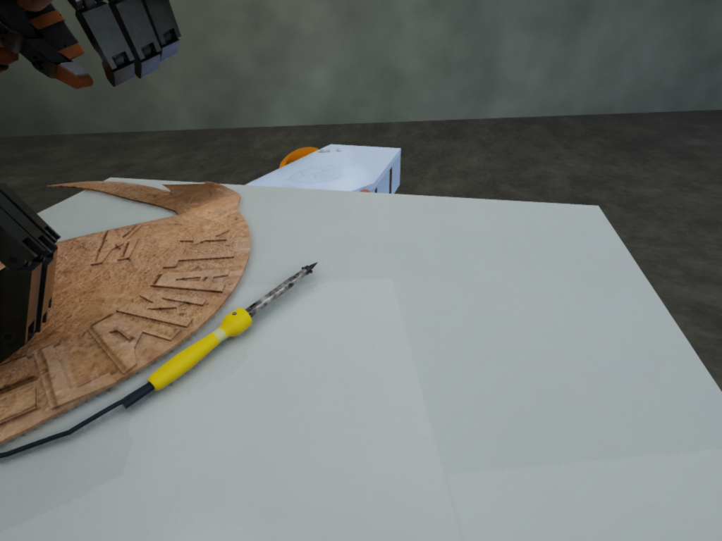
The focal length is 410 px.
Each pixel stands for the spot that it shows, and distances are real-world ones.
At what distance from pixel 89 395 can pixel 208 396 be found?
9.9cm

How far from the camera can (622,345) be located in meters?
0.392

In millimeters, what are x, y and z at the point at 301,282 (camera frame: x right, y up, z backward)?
(-72, -15, -490)

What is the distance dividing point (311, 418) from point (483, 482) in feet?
0.447

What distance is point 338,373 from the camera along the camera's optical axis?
0.368 m

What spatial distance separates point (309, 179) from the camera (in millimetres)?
1077

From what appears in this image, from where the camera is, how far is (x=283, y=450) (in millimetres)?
305

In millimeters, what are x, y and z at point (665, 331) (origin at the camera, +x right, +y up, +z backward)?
(305, -61, -408)

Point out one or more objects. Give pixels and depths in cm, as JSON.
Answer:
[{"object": "yellow wood-burning pen", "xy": [233, 328], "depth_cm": 40.0}, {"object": "black cord", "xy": [77, 427], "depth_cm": 31.6}, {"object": "brown fish-shaped board", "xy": [107, 337], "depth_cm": 40.2}]

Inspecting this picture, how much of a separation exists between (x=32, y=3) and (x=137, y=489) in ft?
2.338

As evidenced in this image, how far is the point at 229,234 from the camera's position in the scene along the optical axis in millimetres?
585

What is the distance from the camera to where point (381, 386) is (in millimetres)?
355

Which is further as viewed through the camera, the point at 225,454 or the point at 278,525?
the point at 225,454

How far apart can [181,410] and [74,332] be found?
0.556 feet

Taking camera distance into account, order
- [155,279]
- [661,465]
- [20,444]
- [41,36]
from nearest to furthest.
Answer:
[661,465] → [20,444] → [155,279] → [41,36]

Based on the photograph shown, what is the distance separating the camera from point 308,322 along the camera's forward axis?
1.402 feet

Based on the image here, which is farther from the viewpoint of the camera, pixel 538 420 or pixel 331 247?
pixel 331 247

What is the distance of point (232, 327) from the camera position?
0.400 meters
